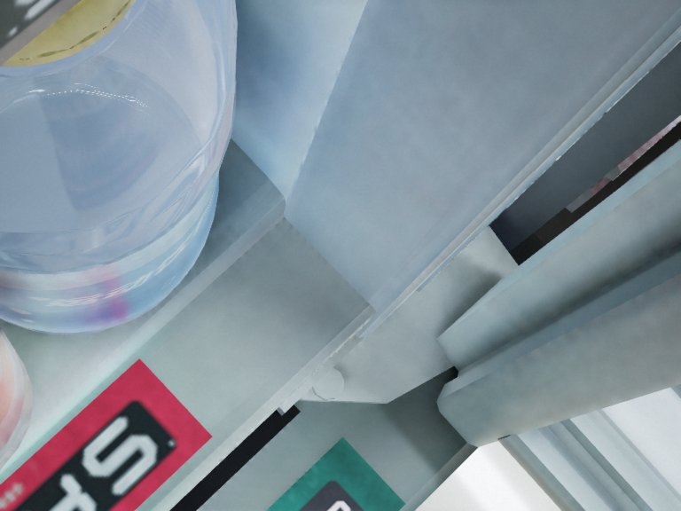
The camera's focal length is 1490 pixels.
Prompt: How far does the point at (141, 392) lie from the point of view of this shot? Answer in a sentence.
Response: The camera is 38.7 centimetres from the point at (141, 392).

Prompt: Say the depth of the point at (539, 55). Tell me briefly.
Response: Looks like 21.0 centimetres.

Prompt: In this photo, does the point at (626, 499) lie less than 30 centimetres from the point the shot was taken from?
Response: no

Prompt: At what distance from the camera does the point at (610, 467) appear? Tell me briefly.
Response: About 40.4 centimetres from the camera.

Prompt: How far is the point at (403, 316) from me, looking through this camera? Answer in a sentence.
Response: I'd estimate 46.1 centimetres.

Prompt: What's the distance from my viewpoint to the point at (416, 330)? Answer in a sentence.
Response: I'd estimate 46.1 centimetres.

Prompt: Please tell me the depth of the point at (535, 66) as seen from the camera. Tell me briefly.
Response: 21.4 centimetres or so.

Prompt: how far between the point at (539, 55) and the point at (610, 467)
Tell me briefly.
Response: ~21.7 centimetres

